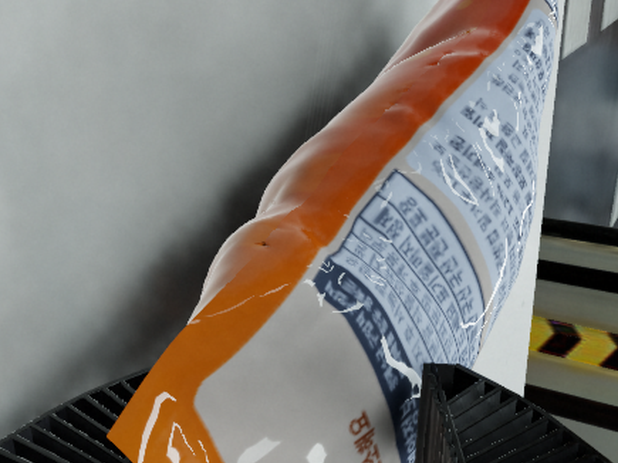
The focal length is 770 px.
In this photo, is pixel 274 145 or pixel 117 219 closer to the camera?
pixel 117 219

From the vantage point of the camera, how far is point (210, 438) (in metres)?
0.136

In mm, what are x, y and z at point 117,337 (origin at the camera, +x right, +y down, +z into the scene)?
(-44, 25, 179)

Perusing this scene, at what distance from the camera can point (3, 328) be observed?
0.494 ft

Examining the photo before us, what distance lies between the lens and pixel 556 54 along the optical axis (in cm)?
50.7

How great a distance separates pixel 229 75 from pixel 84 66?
4.9cm

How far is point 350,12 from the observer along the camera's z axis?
0.252 metres

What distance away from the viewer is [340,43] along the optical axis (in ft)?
0.819

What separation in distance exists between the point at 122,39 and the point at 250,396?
8.2cm

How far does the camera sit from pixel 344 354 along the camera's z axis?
5.61 inches

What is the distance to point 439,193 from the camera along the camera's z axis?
0.168 meters

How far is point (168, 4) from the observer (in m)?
0.178

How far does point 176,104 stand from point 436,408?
94 mm

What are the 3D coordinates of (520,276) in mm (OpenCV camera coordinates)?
(149, 32, 537)

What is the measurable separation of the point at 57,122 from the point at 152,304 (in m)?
0.053

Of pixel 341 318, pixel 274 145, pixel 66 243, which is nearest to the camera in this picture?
pixel 341 318

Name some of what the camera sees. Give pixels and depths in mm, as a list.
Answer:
- orange snack bag [236, 396]: 133 mm
